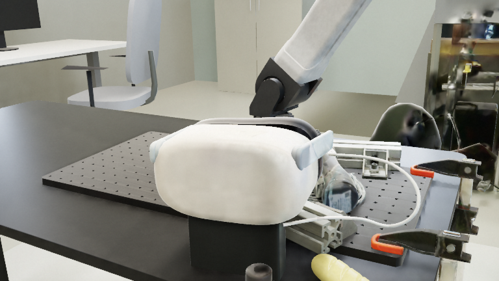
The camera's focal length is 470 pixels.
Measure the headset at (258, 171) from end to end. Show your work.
Physical span: about 18.8 cm
Endpoints: (154, 171), (322, 171)
Span in pixels = 322 - 154 = 168 px
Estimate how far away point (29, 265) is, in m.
1.913
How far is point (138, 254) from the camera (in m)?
0.588
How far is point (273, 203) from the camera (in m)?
0.483
